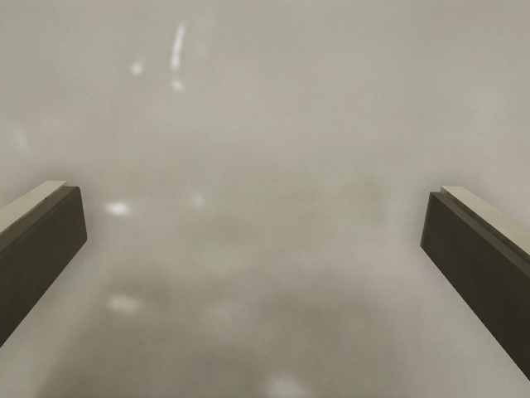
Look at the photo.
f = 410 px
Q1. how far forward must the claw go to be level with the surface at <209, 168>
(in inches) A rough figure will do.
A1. About 1 in

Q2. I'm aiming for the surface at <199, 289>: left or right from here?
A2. Left

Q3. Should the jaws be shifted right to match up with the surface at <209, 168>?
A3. Nope

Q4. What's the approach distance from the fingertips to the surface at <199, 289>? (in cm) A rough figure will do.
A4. About 1 cm

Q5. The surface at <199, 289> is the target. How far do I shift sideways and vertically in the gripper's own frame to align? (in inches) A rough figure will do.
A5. 1 in to the left, 1 in down

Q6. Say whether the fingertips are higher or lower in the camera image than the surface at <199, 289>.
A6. Higher

